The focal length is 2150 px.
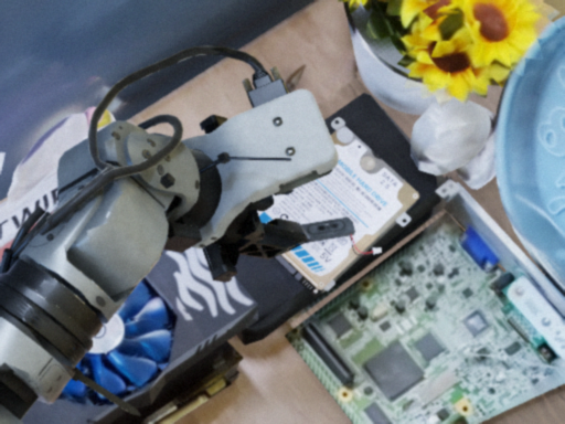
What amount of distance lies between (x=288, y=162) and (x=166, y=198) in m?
0.078

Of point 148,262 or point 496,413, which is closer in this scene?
point 148,262

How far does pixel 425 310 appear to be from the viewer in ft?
4.591

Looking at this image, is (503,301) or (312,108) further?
(503,301)

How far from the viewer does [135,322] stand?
4.315ft

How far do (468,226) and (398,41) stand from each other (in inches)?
5.56

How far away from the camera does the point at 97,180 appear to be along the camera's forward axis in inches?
44.51

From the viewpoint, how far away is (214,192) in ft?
4.027

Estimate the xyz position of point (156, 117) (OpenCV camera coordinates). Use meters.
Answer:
(-0.073, -0.054, 1.232)

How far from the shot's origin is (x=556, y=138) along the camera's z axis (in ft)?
4.504

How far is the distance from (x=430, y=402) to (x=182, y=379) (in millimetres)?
164

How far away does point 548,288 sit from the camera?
138.4cm

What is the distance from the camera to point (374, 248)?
54.01 inches

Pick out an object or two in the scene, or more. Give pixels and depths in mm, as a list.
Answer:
- small black electronic module (344,224): 1373 mm
- green circuit board (491,346): 1394 mm

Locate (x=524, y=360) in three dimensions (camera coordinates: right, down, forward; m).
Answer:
(0.157, 0.096, 1.392)

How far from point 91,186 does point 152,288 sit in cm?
21.7

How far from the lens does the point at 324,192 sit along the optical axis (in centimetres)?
138.8

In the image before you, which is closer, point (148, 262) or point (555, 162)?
point (148, 262)
